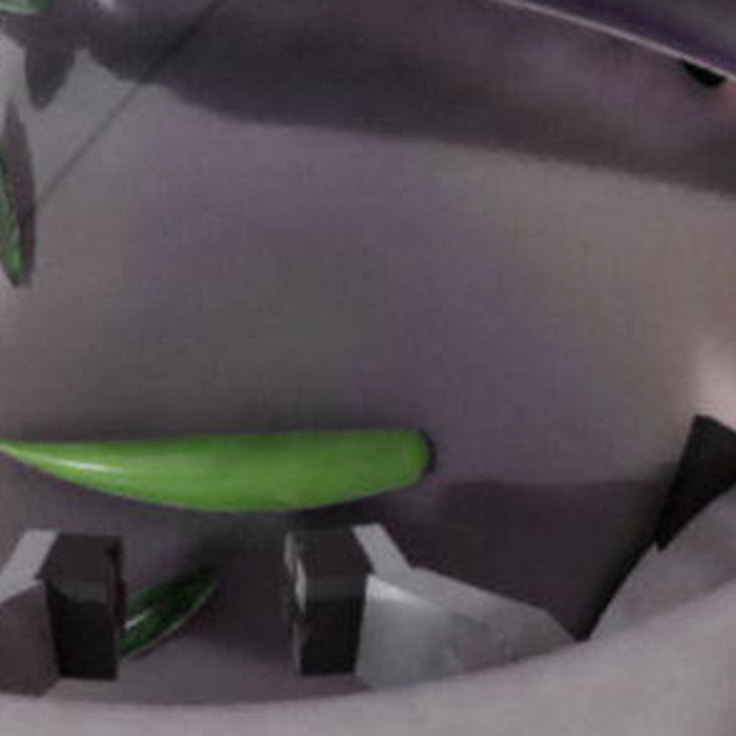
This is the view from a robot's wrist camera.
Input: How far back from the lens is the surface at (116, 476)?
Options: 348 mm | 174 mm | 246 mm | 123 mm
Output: 123 mm
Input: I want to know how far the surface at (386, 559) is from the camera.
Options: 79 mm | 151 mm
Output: 79 mm
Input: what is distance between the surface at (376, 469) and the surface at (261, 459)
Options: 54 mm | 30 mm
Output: 30 mm
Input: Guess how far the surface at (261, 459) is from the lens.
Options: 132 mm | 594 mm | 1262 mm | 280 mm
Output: 132 mm
